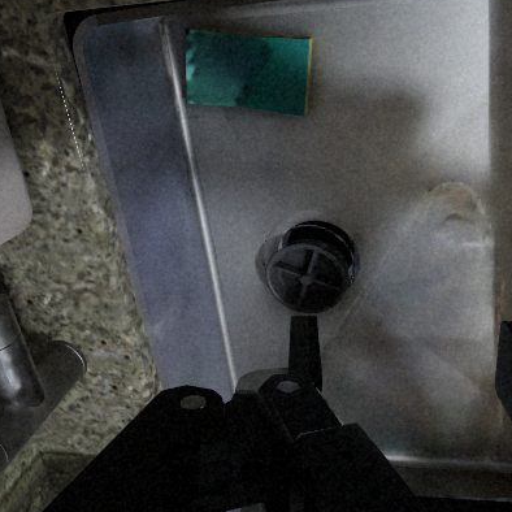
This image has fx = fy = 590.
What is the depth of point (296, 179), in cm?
58.1
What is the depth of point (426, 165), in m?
0.550
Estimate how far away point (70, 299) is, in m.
0.491
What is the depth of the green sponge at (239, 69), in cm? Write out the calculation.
Physical span ≈ 11.4 cm
Opposite edges: (186, 65), (310, 76)
Span in pixels = sqrt((310 - 186)^2 + (76 - 65)^2) = 124 px
Distance from the camera = focal length * physical span / span in pixels = 590 * 11.4 / 124 = 54.2 cm
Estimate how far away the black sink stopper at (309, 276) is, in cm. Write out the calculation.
Physical span ≈ 8.5 cm
Opposite edges: (265, 276), (349, 276)
Span in pixels = 349 - 265 = 84 px
Distance from the camera = focal length * physical span / span in pixels = 590 * 8.5 / 84 = 59.7 cm
